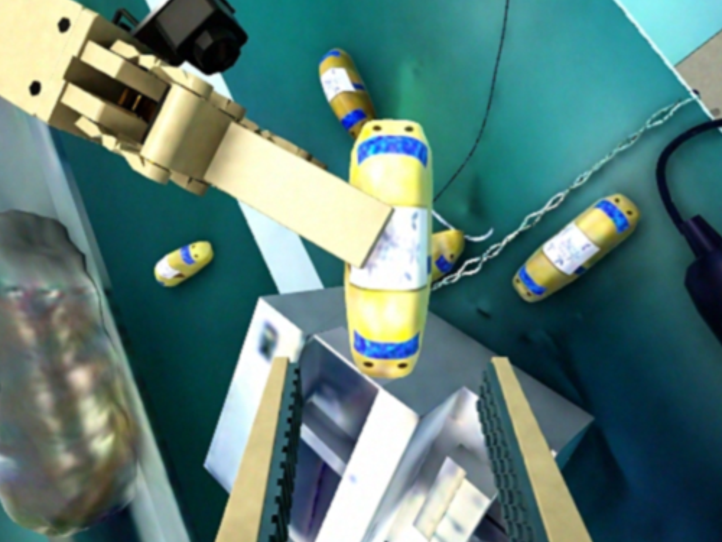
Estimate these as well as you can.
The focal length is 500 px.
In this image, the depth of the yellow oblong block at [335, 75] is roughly 41.4 cm.
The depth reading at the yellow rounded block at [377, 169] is 15.6 cm.
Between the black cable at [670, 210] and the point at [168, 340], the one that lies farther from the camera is the point at [168, 340].
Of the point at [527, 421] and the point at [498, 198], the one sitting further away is the point at [498, 198].
